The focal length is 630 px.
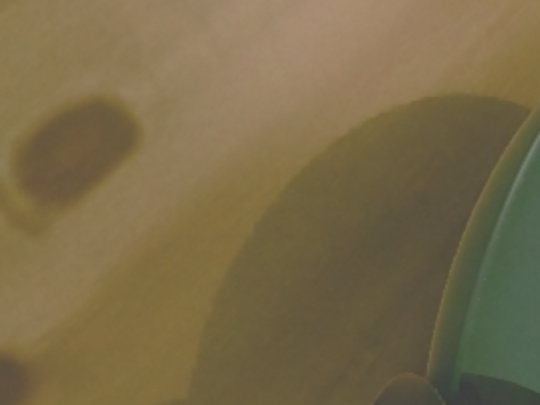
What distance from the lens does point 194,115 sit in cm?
15.8

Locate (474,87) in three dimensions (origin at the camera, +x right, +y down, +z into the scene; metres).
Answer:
(0.068, -0.038, 0.201)

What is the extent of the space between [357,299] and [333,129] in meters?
0.05

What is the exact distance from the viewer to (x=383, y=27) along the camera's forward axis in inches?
7.17

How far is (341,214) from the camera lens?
0.18 metres

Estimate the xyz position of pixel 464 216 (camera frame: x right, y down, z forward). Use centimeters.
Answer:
(6.4, 0.5, 20.4)

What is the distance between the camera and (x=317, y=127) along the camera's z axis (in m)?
0.17

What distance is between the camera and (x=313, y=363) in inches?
7.12

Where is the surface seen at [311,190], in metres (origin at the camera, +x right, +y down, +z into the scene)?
(0.011, -0.003, 0.176)

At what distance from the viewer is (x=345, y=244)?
182mm

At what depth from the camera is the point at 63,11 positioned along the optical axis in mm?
140

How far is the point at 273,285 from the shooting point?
17.3 centimetres

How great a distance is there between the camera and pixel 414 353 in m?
0.20
